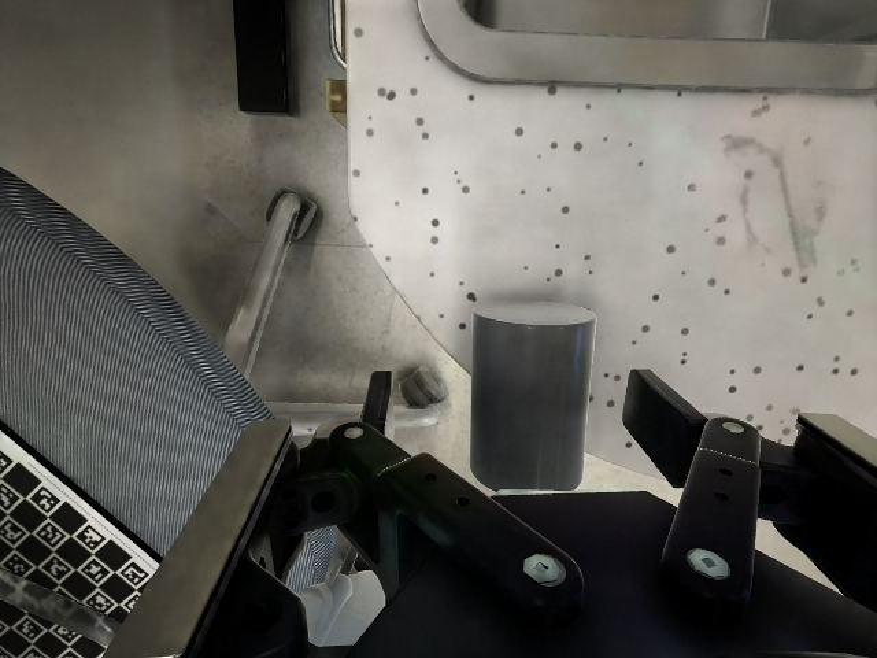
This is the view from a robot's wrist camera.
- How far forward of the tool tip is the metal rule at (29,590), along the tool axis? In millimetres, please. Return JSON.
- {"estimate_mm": 117}
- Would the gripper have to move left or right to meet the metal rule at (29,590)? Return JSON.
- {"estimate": "left"}
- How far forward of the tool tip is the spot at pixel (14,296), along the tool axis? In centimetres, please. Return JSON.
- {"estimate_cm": 14.7}
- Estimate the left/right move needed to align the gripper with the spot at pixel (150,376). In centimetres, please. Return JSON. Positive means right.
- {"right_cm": -22.0}
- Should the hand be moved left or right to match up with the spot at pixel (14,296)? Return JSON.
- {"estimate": "left"}
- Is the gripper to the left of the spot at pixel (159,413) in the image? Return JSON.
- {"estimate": false}
